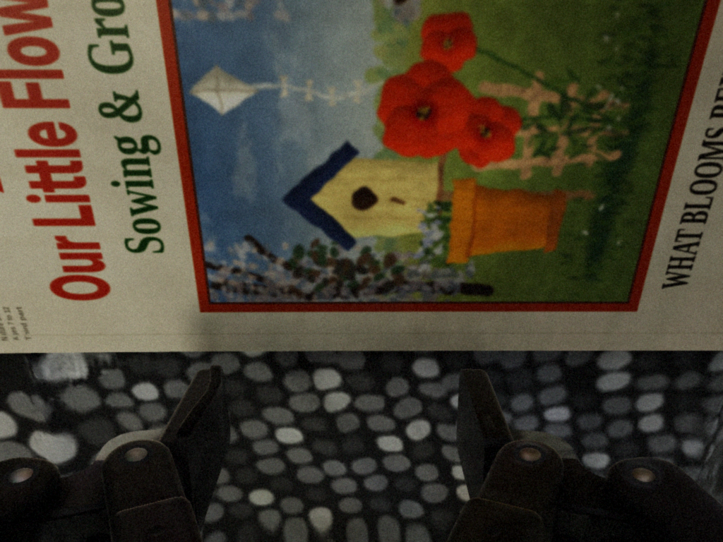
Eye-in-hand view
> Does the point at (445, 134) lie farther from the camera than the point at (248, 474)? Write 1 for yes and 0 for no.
0
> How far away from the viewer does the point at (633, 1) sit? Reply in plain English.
Maybe 127 mm.
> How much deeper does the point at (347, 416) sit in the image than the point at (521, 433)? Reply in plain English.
The point at (347, 416) sits 66 mm further back.
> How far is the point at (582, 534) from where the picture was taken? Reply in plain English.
That's 117 mm.
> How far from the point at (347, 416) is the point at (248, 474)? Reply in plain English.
I'd say 40 mm.
